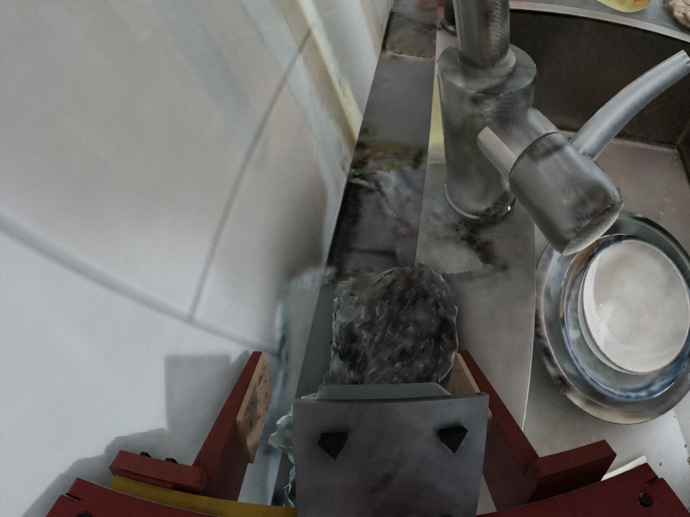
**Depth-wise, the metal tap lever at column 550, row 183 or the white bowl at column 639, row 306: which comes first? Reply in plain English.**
The metal tap lever is in front.

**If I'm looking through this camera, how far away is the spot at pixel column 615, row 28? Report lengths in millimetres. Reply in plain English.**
Approximately 246mm.

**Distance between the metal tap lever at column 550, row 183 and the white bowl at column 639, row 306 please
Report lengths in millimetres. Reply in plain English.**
It's about 302mm.

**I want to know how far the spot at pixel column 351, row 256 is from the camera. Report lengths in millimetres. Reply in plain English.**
Roughly 214mm.

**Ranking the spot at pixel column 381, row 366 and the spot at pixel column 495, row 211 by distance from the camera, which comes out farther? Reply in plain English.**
The spot at pixel column 495, row 211 sits farther back.

